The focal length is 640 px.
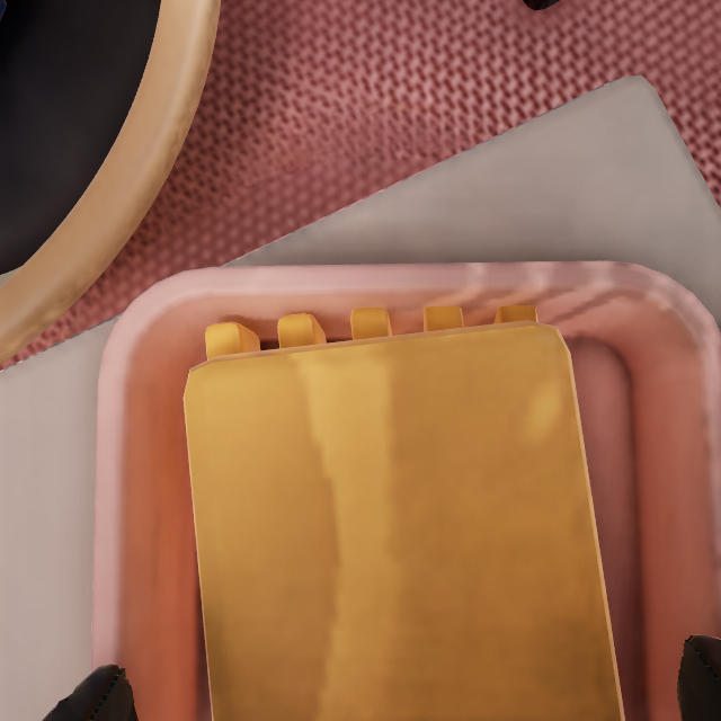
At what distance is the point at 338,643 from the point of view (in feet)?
0.33

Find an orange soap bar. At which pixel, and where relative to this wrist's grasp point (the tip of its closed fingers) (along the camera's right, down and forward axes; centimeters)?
(437, 506), offset (0.6, -2.4, 0.7)

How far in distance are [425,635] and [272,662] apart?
24mm

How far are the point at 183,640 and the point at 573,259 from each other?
0.363 ft

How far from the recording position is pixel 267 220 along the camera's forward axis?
351 mm

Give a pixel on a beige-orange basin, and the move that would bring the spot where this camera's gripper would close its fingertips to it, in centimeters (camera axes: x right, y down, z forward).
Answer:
(88, 230), offset (-10.3, -9.4, 13.3)

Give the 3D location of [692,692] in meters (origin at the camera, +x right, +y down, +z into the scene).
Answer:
(0.046, 0.046, 0.089)

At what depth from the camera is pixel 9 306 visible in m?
0.23

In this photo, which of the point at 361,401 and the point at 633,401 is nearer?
the point at 361,401

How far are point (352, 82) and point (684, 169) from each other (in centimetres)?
25.9

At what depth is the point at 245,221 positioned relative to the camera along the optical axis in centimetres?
35.2

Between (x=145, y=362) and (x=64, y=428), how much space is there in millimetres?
35

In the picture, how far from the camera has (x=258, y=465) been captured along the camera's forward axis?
103 mm

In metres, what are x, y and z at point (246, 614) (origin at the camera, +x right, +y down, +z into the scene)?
(-0.018, 0.040, 0.101)

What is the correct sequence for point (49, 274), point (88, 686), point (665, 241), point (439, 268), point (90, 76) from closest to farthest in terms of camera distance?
point (88, 686) → point (439, 268) → point (665, 241) → point (49, 274) → point (90, 76)

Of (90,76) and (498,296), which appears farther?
(90,76)

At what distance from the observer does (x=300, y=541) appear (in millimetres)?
101

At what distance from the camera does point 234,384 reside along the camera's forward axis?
104mm

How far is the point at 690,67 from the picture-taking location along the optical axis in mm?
350
